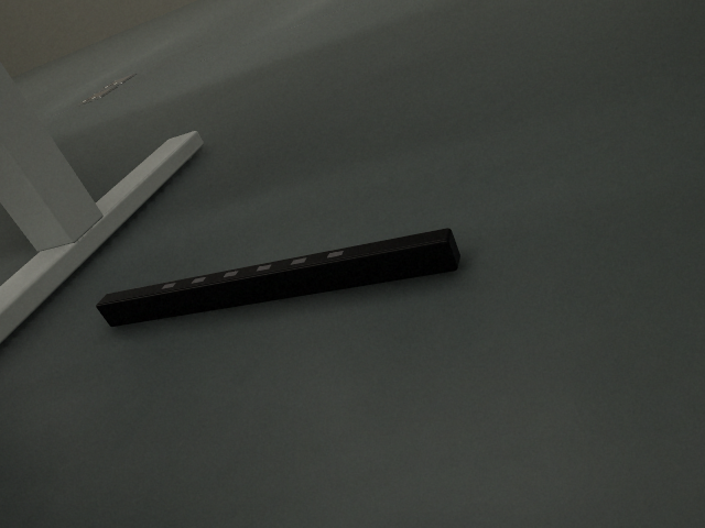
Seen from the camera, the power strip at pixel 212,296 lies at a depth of 504 mm.
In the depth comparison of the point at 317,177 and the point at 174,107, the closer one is the point at 317,177.
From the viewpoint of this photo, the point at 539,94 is 637 mm away.
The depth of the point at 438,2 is 1232 mm.
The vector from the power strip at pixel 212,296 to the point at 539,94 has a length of 385 mm.
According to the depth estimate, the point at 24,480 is 420 mm from the camera.
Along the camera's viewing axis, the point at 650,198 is 411 mm out.
